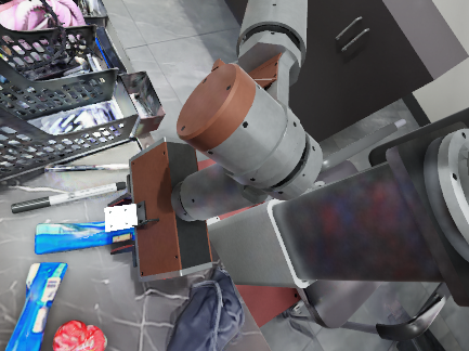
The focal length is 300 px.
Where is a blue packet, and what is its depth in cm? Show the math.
Location: (96, 235)
Edges: (84, 223), (85, 248)
Apparent size = √((85 - 84)² + (248 - 223)²) = 25 px
Physical size ≈ 3.6 cm
Distance = focal length × physical size / apparent size = 300 × 3.6 / 25 = 43.2 cm
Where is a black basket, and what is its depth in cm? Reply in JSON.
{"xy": [23, 131], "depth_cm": 33.8}
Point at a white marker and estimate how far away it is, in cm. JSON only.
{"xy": [96, 191], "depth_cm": 46.6}
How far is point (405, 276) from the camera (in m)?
0.314
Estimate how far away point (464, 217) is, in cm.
25.2
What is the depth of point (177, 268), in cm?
31.0
